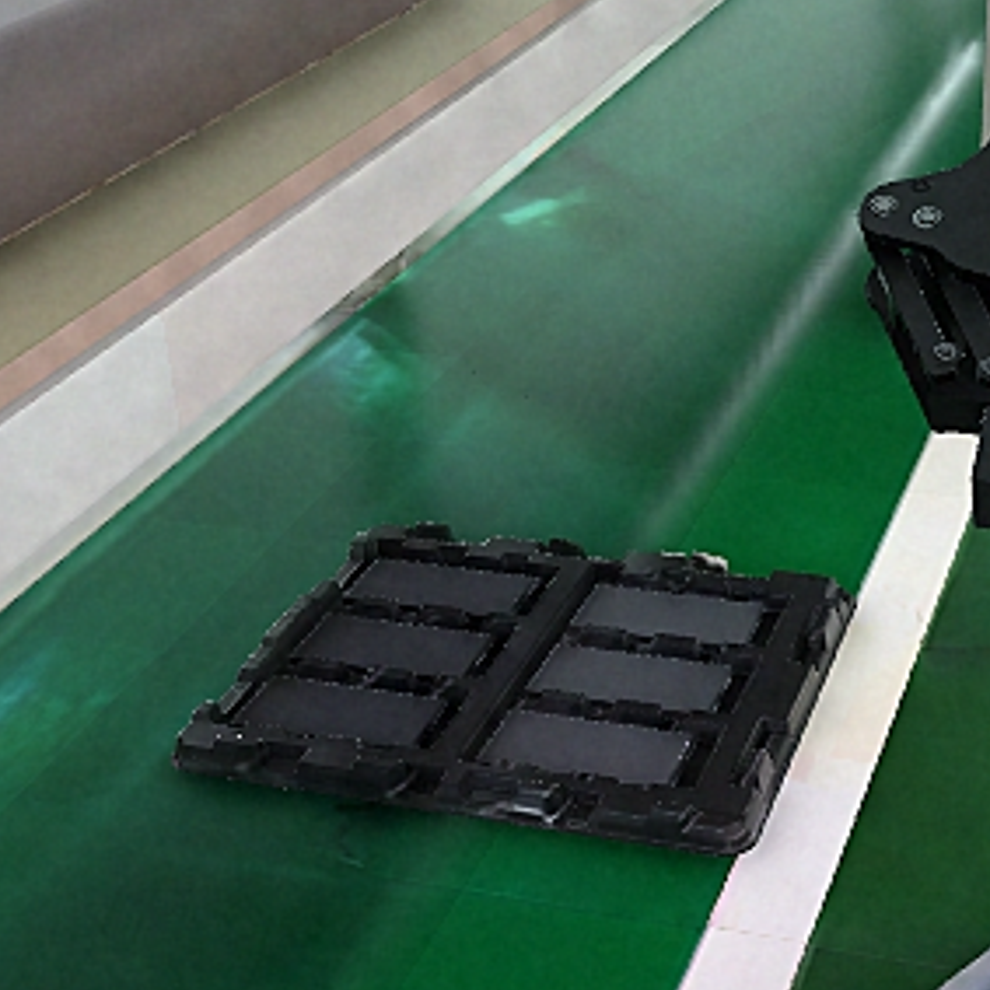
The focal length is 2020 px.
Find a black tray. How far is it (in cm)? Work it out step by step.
Position in the image: (778, 711)
Opposite edges: (266, 634), (808, 720)
Apparent span = sqrt((808 - 266)^2 + (720 - 634)^2) = 549 px
Real span ≈ 26.3 cm
Depth = focal length * real span / apparent span = 2020 * 26.3 / 549 = 96.8 cm
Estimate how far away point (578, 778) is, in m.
0.851
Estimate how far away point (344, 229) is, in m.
0.330
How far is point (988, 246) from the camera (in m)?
0.418
